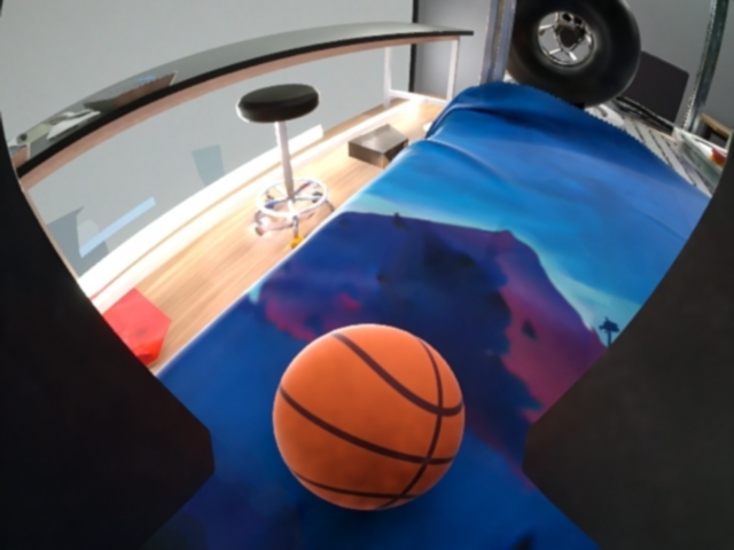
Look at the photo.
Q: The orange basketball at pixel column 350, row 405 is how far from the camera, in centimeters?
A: 7.7
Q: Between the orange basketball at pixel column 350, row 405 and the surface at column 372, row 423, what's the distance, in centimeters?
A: 0.7
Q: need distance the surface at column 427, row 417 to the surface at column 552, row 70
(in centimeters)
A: 54.5
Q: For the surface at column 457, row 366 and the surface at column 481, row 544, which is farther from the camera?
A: surface at column 457, row 366
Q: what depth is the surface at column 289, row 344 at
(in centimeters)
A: 15.9
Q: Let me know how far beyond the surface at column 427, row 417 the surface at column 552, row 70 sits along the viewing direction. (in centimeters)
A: 31.9
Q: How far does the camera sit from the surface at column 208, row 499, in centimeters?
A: 10.4
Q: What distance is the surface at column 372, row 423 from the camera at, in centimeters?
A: 7.4
